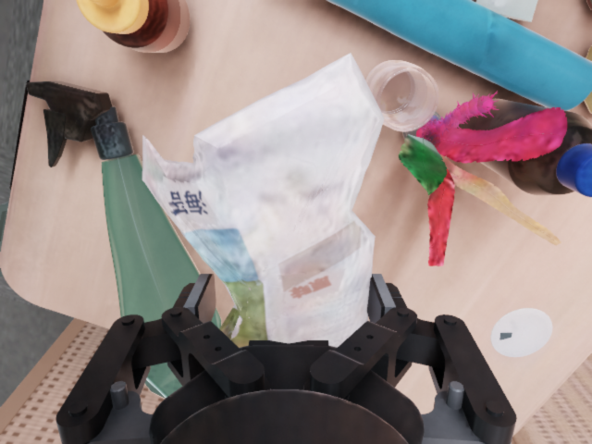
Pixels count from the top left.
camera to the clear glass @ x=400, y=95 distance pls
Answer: 0.364m
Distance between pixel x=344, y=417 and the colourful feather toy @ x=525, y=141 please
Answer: 0.245m
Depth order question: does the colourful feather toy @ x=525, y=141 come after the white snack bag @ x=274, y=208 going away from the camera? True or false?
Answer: true
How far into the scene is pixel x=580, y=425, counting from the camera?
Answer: 0.782m
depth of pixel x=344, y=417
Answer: 0.087m
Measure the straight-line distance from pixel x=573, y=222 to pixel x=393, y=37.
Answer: 0.281m
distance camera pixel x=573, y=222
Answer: 0.427m
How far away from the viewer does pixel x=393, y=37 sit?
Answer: 0.354m
